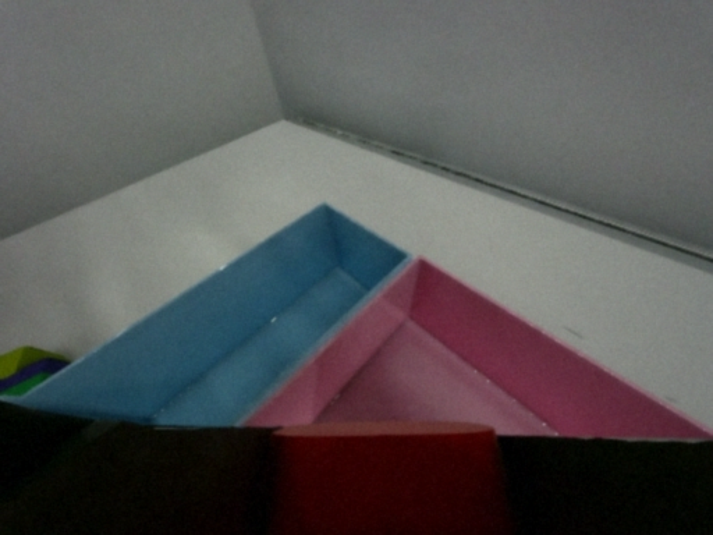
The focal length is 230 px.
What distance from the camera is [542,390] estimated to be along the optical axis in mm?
113

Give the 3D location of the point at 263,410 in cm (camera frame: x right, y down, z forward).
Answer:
(-3.3, 5.2, 8.2)

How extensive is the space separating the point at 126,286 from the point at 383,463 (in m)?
0.284

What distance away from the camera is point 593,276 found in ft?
0.610

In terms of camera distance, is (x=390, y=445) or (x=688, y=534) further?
(x=390, y=445)

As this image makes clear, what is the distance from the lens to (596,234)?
0.212 meters

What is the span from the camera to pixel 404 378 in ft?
0.483

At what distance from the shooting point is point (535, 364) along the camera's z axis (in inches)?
4.12

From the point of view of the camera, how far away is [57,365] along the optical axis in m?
0.149

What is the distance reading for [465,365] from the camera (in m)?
0.149

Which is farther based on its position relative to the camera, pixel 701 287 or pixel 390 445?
pixel 701 287

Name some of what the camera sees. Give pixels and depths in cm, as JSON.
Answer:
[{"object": "light blue container", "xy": [205, 329], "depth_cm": 13.8}, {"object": "dark blue toy brick", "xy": [50, 364], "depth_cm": 14.6}]

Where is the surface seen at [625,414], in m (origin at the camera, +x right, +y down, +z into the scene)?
(0.102, 0.055, 0.086)

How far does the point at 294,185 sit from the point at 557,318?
0.303 m

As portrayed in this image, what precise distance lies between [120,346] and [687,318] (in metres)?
0.348

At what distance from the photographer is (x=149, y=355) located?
121mm

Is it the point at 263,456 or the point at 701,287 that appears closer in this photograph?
the point at 263,456

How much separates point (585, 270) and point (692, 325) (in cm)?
6.4
